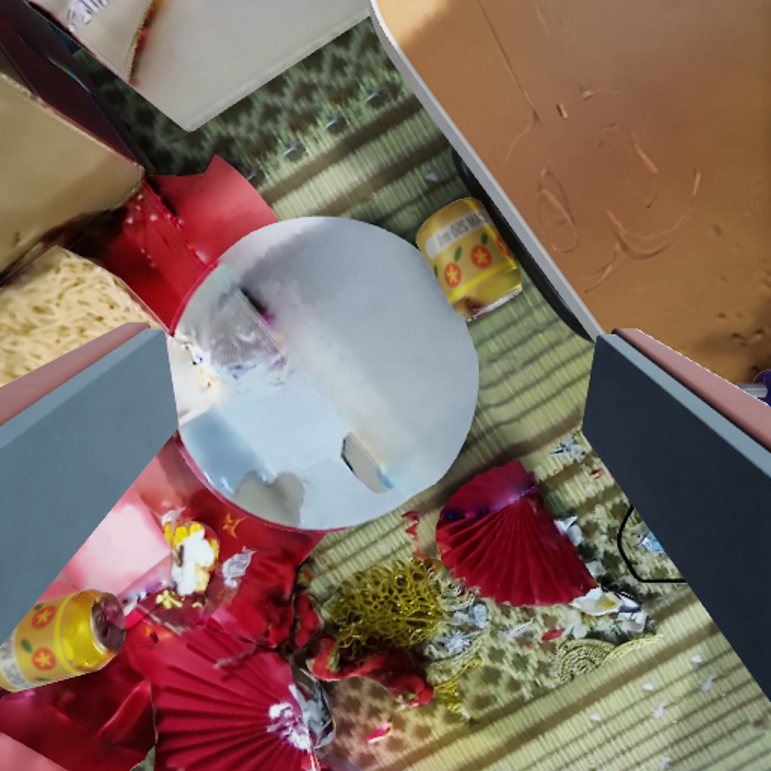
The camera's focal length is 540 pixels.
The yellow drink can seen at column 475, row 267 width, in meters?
It measures about 0.064 m.
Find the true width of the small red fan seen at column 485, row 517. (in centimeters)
Just about 11.0 cm.
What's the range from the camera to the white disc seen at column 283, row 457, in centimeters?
Approximately 47.1 cm.
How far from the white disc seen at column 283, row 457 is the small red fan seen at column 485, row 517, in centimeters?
Best guess: 19.5 cm.
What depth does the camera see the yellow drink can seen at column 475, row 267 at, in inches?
The yellow drink can seen at column 475, row 267 sits about 17.5 in away.
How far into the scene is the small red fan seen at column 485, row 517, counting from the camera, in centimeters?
It's about 50.5 cm away.
